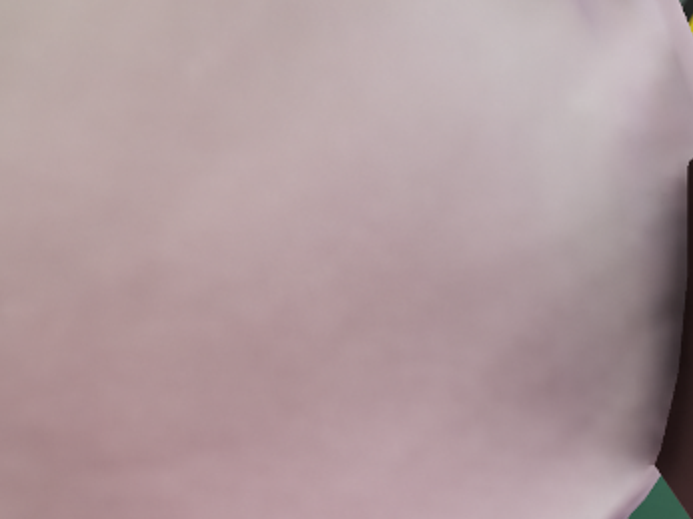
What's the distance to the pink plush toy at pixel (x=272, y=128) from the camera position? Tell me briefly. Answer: Its depth is about 2.7 inches.
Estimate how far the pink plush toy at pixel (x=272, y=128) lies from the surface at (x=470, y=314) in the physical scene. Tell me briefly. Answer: They're about 0.6 inches apart.
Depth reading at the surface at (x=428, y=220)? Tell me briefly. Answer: 2.8 inches, roughly.
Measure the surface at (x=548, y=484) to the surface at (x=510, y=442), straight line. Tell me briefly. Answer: It comes to 0.2 inches.
